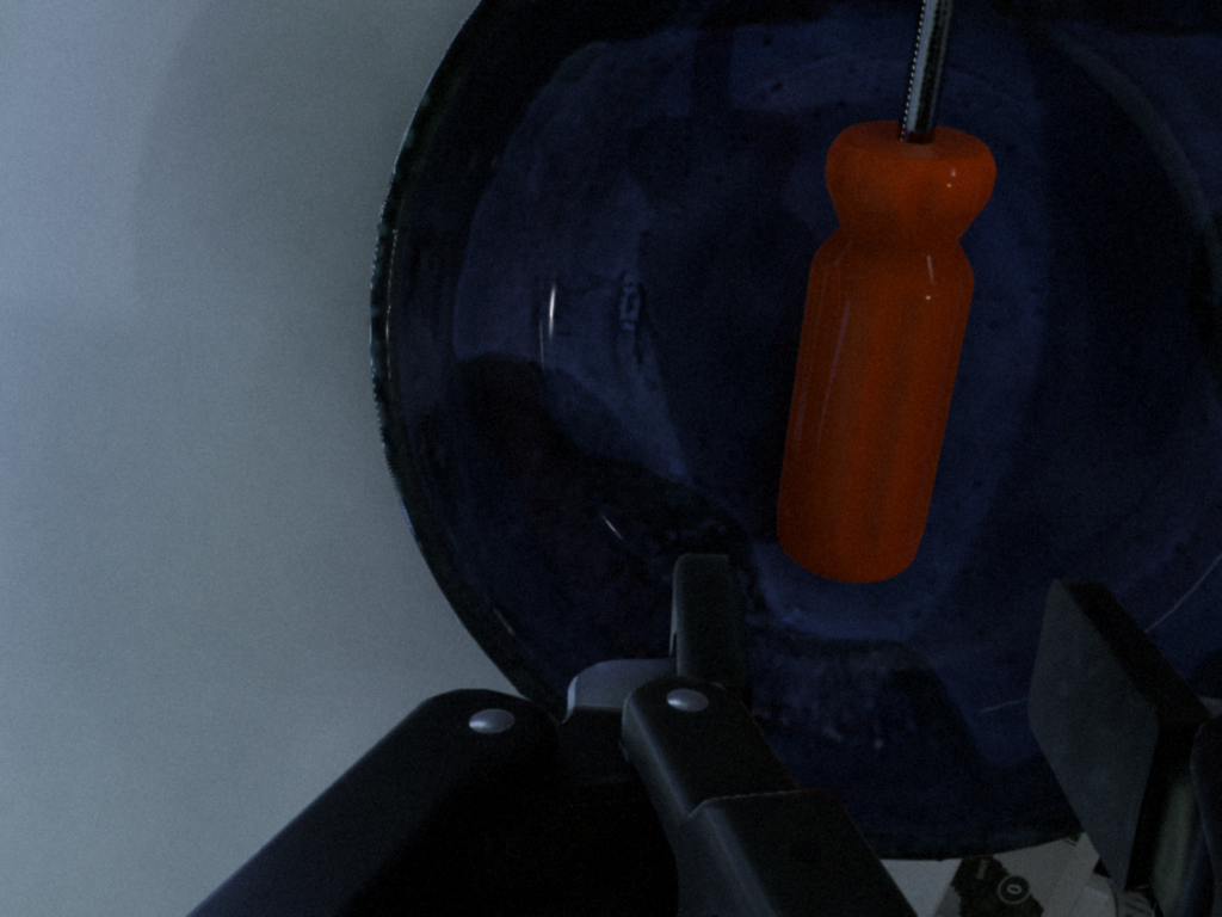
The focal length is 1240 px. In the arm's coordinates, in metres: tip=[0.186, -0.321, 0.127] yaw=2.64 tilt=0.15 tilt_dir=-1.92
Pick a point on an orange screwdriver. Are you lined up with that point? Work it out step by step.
Orange screwdriver: at (851, 441)
Where the gripper would land: (819, 508)
Offset right in the picture ≈ 0.003 m
Offset up in the picture ≈ 0.014 m
Picture right, in the arm's axes = (cos(yaw), sin(yaw)) = (cos(2.64), sin(2.64)) = (-0.877, 0.481)
Picture up, in the arm's axes = (-sin(yaw), cos(yaw)) = (-0.481, -0.877)
Move = offset right × picture right + offset up × picture up = 0.003 × (-0.877, 0.481) + 0.014 × (-0.481, -0.877) = (-0.009, -0.011) m
Goal = tip + move = (0.186, -0.321) + (-0.009, -0.011) = (0.177, -0.332) m
Distance to move = √((-0.009)² + (-0.011)²) = 0.014 m
Lined up (within 0.02 m)? 0.014 < 0.02, so yes
